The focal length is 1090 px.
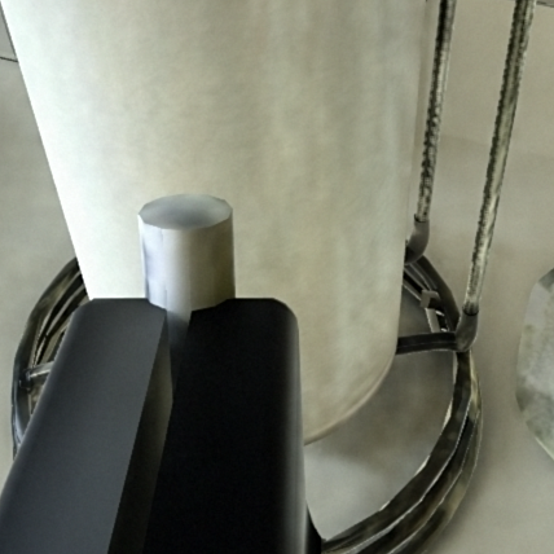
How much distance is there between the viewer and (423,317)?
0.418 meters

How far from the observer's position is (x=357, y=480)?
0.377 metres

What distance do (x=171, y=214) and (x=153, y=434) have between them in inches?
0.54

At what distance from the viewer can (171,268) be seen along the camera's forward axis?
6.6 centimetres

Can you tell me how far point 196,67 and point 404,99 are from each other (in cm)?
6.2

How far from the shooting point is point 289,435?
0.056 meters

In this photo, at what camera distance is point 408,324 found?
417mm

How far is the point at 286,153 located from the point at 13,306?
225mm

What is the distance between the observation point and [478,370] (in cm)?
40.2

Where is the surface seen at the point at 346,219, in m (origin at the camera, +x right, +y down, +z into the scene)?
(0.017, -0.014, 0.264)

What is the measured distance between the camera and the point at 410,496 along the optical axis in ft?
1.107

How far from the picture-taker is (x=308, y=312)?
0.935ft

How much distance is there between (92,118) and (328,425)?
14.1 centimetres

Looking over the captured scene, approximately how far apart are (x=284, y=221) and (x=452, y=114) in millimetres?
253

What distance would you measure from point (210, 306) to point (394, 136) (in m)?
0.198

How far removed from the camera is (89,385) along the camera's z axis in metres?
0.060

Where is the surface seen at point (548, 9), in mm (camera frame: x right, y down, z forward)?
(133, -131, 528)

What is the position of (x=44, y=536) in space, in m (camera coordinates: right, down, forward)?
(-0.010, 0.011, 0.049)
